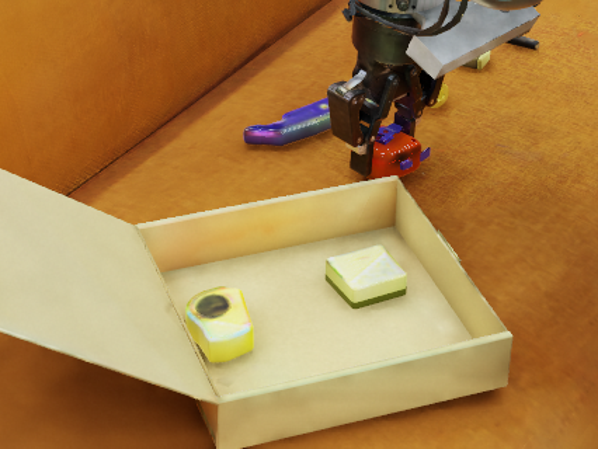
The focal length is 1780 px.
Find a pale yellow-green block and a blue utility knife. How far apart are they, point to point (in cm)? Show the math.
Pale yellow-green block: at (351, 275), depth ~ 148.9 cm
Blue utility knife: at (281, 135), depth ~ 169.6 cm
Offset across the image ~ 14.4 cm
Depth offset = 169.6 - 148.9 = 20.7 cm
Distance = sqrt(offset across the image**2 + depth offset**2) = sqrt(14.4**2 + 20.7**2) = 25.2 cm
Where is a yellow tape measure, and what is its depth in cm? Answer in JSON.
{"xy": [209, 327], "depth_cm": 142.1}
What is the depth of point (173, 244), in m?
1.515
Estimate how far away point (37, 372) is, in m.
1.419
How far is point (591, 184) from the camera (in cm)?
166.4
